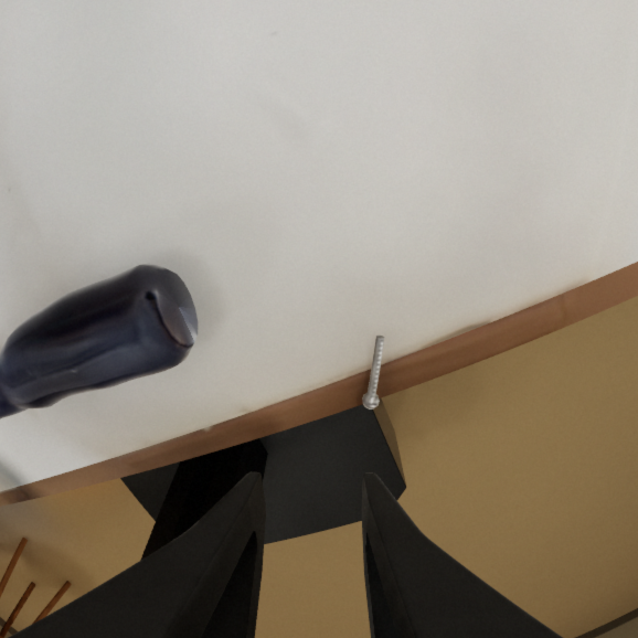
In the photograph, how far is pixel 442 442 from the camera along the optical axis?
1.137m

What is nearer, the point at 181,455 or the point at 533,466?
the point at 181,455

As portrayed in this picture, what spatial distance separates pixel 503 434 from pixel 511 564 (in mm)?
676

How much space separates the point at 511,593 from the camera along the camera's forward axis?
1442mm

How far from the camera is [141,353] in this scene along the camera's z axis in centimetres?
11.3

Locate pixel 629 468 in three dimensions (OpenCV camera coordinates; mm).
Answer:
(1064, 521, 1188)

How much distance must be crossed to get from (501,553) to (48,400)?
1635mm

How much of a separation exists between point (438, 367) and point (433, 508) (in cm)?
126.6

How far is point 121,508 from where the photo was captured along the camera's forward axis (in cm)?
128.3

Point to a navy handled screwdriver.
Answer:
[105, 319]

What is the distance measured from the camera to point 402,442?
1138mm

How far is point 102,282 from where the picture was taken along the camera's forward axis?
119 millimetres

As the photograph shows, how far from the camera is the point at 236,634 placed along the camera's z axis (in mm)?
75

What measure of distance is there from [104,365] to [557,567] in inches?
74.96

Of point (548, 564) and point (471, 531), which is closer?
point (471, 531)

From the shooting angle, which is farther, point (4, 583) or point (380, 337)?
point (4, 583)

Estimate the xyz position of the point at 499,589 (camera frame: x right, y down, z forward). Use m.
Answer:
(0.708, 1.093, 1.428)

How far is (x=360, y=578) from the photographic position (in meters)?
1.379
